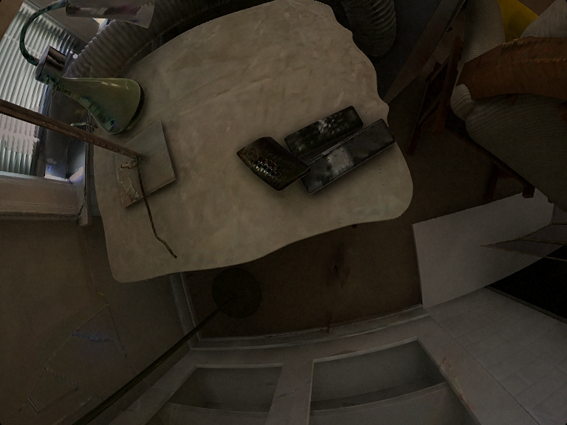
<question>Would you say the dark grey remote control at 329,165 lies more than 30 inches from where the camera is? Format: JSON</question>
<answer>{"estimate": false}</answer>
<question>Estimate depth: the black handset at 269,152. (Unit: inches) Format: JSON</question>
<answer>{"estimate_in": 14.9}</answer>
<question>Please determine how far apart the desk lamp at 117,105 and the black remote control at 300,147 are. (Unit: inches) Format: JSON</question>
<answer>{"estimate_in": 16.0}</answer>
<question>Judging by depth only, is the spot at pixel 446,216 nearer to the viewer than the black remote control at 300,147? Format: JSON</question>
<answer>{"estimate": false}</answer>
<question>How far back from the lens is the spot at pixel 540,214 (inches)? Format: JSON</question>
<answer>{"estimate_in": 30.7}</answer>
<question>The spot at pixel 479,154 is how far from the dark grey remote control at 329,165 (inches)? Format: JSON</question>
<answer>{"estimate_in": 39.7}</answer>
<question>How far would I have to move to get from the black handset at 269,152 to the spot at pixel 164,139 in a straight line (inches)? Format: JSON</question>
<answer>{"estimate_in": 9.4}</answer>
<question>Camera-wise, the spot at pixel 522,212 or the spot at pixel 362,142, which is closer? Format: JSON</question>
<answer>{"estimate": "spot at pixel 362,142"}</answer>
